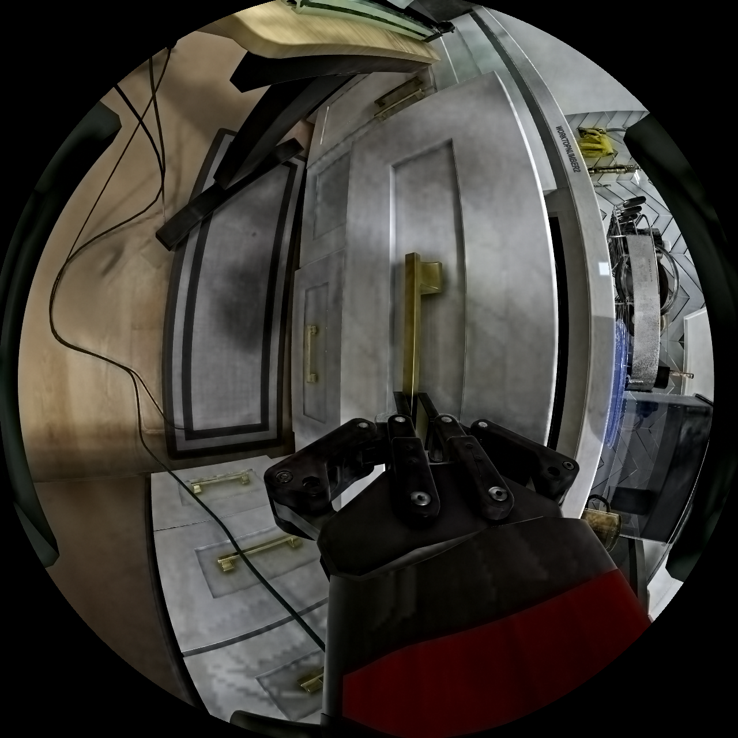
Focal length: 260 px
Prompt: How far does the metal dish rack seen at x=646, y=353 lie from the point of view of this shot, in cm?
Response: Maybe 29.1 centimetres.

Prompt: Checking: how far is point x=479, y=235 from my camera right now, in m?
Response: Maybe 0.139 metres.

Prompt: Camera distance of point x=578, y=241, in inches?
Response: Depth: 10.4 inches.

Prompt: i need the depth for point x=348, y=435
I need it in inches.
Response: Maybe 4.3 inches.

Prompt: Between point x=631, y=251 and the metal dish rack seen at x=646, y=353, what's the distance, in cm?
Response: ~19.2 centimetres

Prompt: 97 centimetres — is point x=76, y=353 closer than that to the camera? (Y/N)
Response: Y

